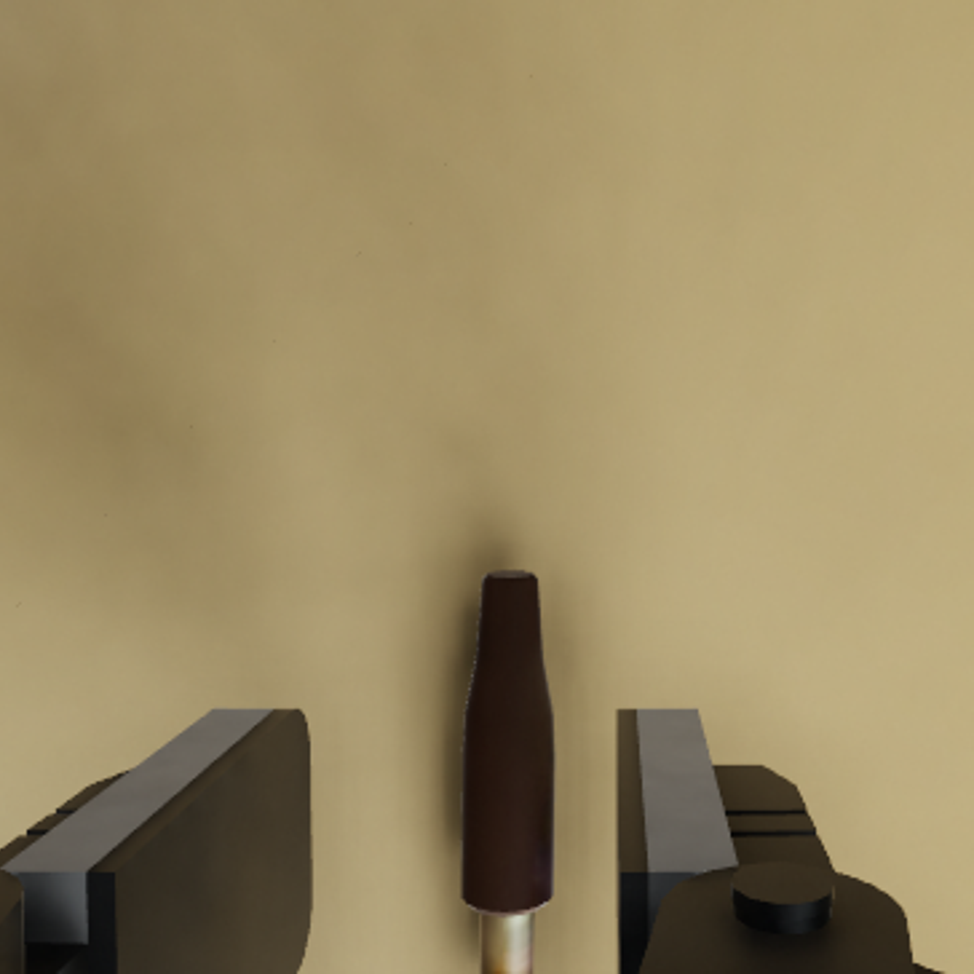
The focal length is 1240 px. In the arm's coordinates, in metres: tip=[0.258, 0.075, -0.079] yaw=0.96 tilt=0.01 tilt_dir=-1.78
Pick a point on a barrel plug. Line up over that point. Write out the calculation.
Barrel plug: pixel (504, 836)
Where the gripper would land: (483, 773)
Gap right in the picture ~ 0.002 m
Gap up in the picture ~ -0.006 m
Picture right, in the arm's axes = (cos(yaw), sin(yaw)) = (cos(0.96), sin(0.96)) = (0.574, 0.819)
Picture up, in the arm's axes = (-sin(yaw), cos(yaw)) = (-0.819, 0.574)
Move = gap right * picture right + gap up * picture up = 0.002 * (0.574, 0.819) + (-0.006) * (-0.819, 0.574) = (0.006, -0.002) m
New position = tip + move = (0.258, 0.075) + (0.006, -0.002) = (0.264, 0.073) m
Distance to move = sqrt(0.006**2 + (-0.002)**2) = 0.006 m
Lined up before moving (within 0.02 m)? 0.006 < 0.02, so yes
